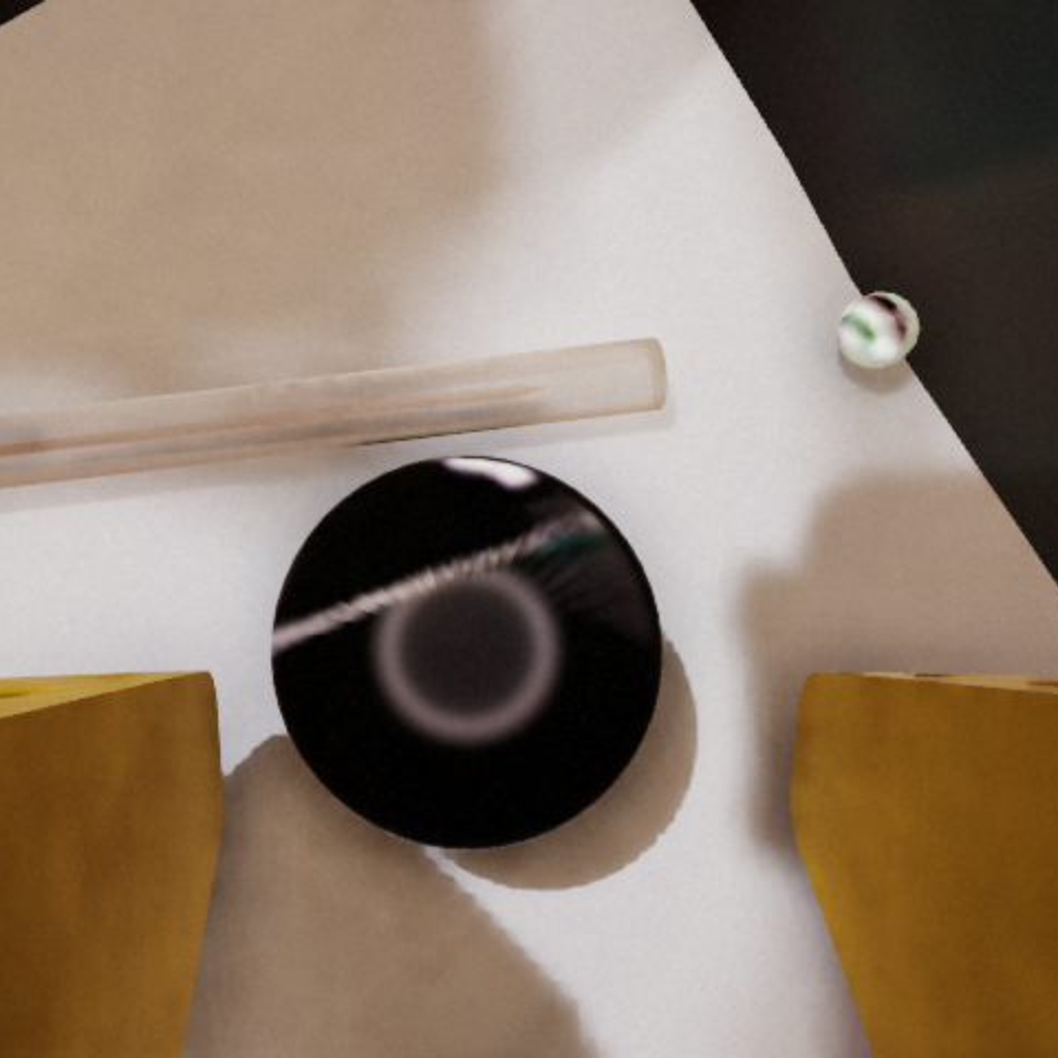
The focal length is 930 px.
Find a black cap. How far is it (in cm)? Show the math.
Pixel: (486, 717)
Opposite edges: (327, 513), (606, 792)
Span in the image = sqrt((606 - 327)^2 + (792 - 513)^2) = 395 px
Physical span ≈ 3.0 cm
Depth = focal length * physical span / span in the image = 930 * 3.0 / 395 = 7.1 cm
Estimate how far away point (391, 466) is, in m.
0.092
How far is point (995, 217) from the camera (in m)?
0.096
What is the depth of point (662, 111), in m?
0.096
